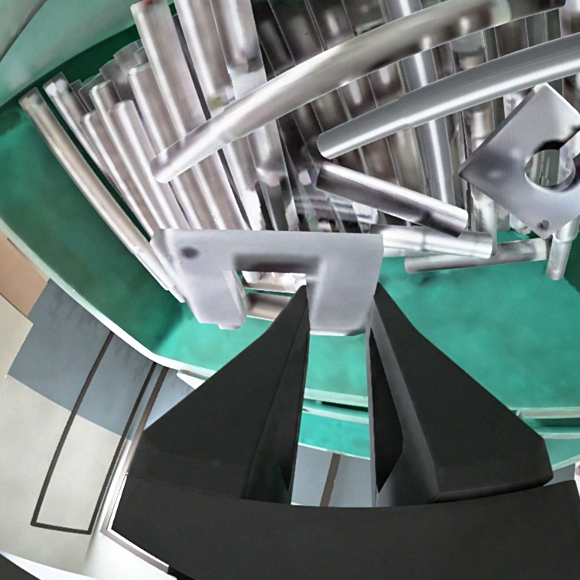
farther from camera: the grey metal plate near 320,256 or the point at 132,146?
A) the point at 132,146 B) the grey metal plate near 320,256
=> A
what depth is the long steel rod near 471,87 at
A) 0.145 metres B) 0.077 metres
=> B
Camera distance of the point at 342,448?
A) 0.071 metres B) 0.122 metres C) 0.352 metres D) 0.207 metres
=> C
Depth to the point at 54,130, please.
A) 0.248 metres B) 0.130 metres C) 0.068 metres D) 0.036 metres
=> B
